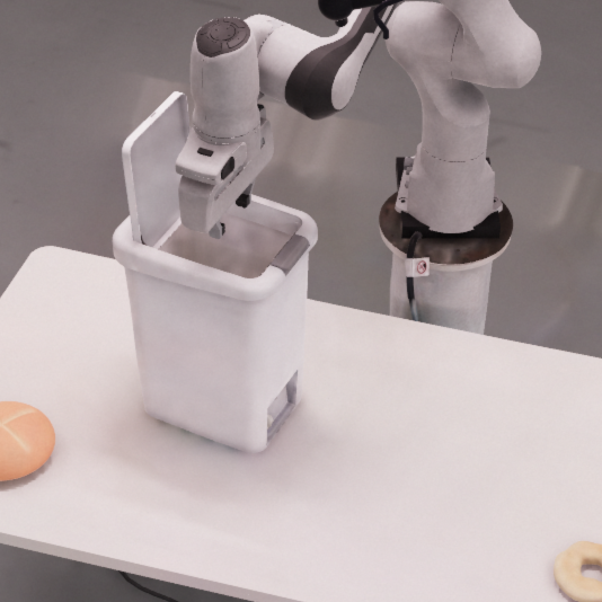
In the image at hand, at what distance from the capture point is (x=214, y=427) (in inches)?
91.82

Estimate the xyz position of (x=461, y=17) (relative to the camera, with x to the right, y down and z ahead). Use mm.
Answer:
(248, -436, 2413)

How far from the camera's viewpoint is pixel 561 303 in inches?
146.81

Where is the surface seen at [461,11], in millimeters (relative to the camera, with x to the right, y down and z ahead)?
(247, -444, 2406)

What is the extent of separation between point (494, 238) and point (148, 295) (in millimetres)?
756

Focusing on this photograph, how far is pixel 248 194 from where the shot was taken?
7.113 feet

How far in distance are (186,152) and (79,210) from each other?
6.606 ft

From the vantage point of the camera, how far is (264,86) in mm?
2029

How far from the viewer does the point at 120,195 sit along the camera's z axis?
4038mm

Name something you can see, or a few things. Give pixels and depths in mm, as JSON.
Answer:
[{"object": "ring bread", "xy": [591, 586], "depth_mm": 2116}]

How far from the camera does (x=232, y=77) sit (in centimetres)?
195.6

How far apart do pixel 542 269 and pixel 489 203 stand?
1152mm

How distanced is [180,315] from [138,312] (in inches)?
3.05

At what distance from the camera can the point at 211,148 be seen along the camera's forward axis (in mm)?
2019

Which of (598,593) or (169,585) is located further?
(169,585)

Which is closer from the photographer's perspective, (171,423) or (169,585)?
(171,423)

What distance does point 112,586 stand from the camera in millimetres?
3084
